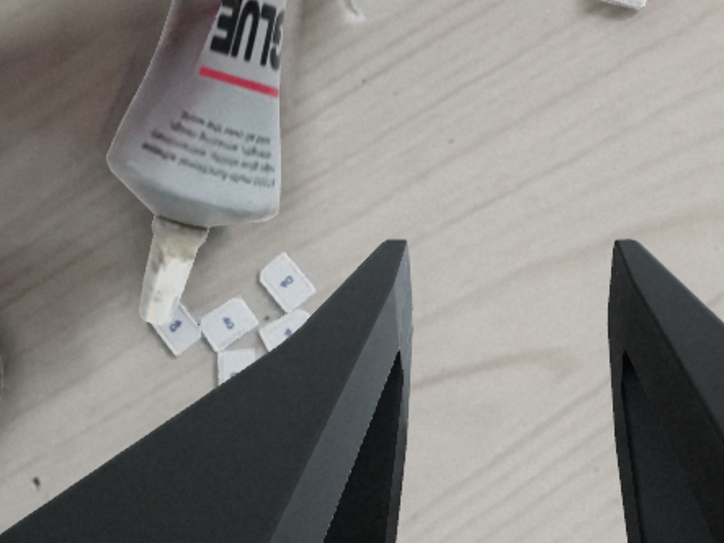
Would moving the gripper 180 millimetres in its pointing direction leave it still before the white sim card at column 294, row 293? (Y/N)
N
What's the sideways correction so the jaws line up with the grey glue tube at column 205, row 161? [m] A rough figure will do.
0.06 metres to the left
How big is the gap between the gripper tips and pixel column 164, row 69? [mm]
102 millimetres
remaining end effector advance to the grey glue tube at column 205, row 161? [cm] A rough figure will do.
7 centimetres
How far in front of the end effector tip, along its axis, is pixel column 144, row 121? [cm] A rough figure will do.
7 centimetres
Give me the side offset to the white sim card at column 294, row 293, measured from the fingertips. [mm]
50 millimetres to the left
